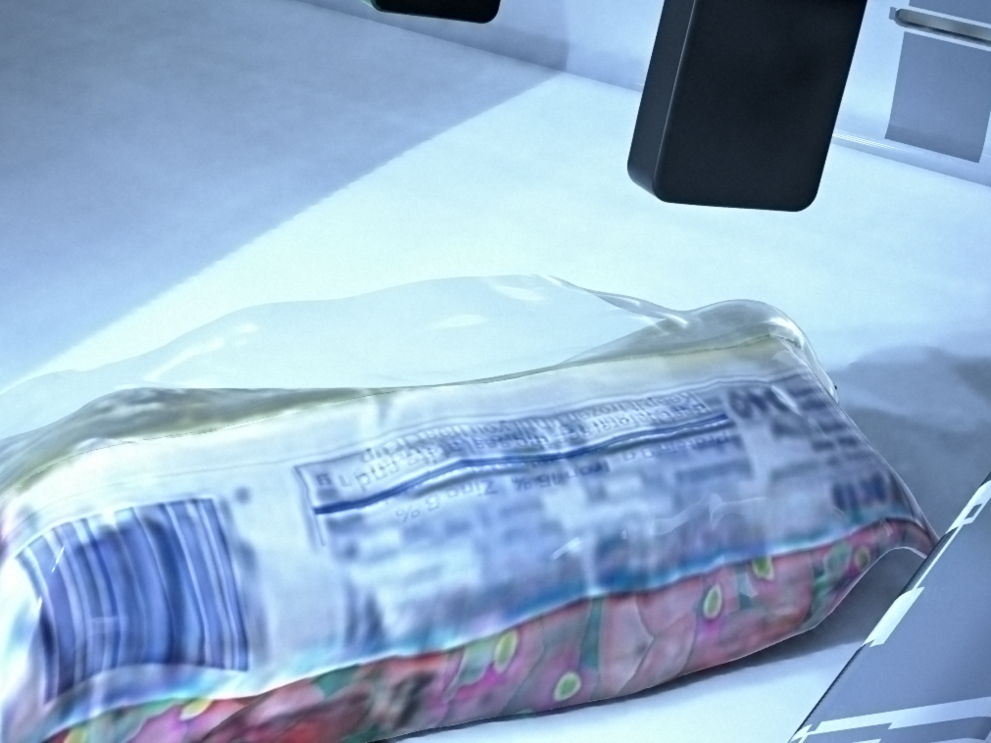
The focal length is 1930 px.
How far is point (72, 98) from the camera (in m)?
0.477
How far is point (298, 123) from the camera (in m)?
0.467
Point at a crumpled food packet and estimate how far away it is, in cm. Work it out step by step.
Position in the image: (167, 594)
Edge pixels: (348, 297), (412, 732)
Span in the image = √((412 - 348)² + (732 - 297)²) = 440 px
Physical span ≈ 6.5 cm
Distance = focal length × physical span / span in the image = 1930 × 6.5 / 440 = 28.5 cm
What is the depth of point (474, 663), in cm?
28.0
